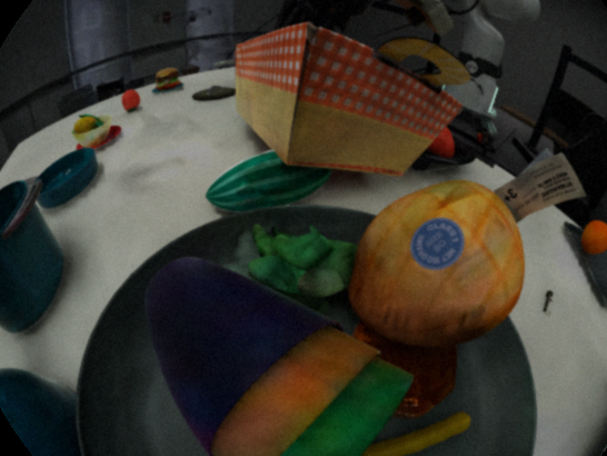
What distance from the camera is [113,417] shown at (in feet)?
0.257

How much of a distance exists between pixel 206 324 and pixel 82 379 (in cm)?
9.1

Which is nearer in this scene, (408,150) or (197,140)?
(408,150)

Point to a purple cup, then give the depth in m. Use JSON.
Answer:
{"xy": [196, 355], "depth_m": 0.067}

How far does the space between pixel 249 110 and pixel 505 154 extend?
0.573 metres

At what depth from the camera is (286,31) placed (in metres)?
0.136

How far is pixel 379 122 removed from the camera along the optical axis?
0.598 ft

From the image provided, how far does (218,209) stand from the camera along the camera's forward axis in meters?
0.225

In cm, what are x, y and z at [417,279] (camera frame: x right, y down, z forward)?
(4.5, 2.1, 9.2)

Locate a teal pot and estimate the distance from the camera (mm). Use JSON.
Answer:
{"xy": [36, 239], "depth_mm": 114}

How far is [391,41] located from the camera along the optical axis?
4.61 inches

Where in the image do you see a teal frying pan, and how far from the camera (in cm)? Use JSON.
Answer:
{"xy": [57, 182], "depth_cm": 24.7}

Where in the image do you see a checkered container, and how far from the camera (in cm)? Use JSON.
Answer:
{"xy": [365, 106], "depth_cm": 16.5}

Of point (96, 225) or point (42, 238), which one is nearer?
point (42, 238)

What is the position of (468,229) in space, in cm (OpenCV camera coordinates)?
(6.5, 0.1, 8.5)

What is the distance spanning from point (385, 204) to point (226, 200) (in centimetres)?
15.5

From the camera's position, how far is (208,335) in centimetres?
7.1

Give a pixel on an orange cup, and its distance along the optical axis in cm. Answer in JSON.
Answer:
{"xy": [335, 359], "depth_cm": 6.6}

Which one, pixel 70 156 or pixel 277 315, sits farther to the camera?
pixel 70 156

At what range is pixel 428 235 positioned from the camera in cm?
9.4

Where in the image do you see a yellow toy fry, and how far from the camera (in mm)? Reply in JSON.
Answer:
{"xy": [414, 443], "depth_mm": 84}

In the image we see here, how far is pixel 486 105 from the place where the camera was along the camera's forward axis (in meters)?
0.465

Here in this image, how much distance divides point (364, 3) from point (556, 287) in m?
0.349
